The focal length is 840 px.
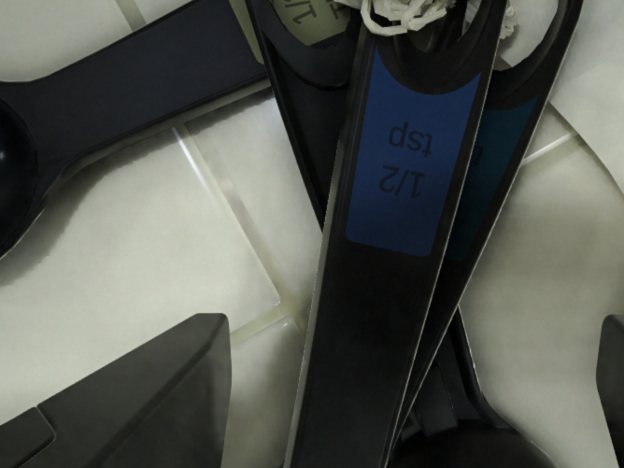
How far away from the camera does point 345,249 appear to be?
128 millimetres

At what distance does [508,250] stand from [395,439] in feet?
0.133

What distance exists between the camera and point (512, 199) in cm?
15.1

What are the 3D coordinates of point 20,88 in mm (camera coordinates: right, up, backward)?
(-50, 25, -145)

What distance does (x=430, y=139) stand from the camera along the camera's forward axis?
12.8 centimetres

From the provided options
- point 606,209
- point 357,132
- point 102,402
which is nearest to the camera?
point 102,402

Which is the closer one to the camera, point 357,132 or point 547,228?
point 357,132

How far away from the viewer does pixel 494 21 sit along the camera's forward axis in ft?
0.419

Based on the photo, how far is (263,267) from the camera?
15.6 cm

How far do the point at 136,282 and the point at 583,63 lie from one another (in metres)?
0.089

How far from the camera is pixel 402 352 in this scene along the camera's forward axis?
12.8 cm

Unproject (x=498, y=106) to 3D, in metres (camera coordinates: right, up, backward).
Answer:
(0.030, 0.020, -0.134)

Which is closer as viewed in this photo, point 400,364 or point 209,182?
point 400,364

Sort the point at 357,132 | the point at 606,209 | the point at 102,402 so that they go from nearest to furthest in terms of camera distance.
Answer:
the point at 102,402 < the point at 357,132 < the point at 606,209

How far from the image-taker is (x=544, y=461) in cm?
14.5

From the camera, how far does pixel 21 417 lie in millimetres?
74

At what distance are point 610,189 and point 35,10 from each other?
10.9 centimetres

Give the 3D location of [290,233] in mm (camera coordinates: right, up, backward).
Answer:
(-4, 0, -155)

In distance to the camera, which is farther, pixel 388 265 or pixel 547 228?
pixel 547 228

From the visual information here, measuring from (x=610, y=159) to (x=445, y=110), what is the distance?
0.120ft

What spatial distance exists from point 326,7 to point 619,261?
0.068 metres

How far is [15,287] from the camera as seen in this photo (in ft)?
0.523
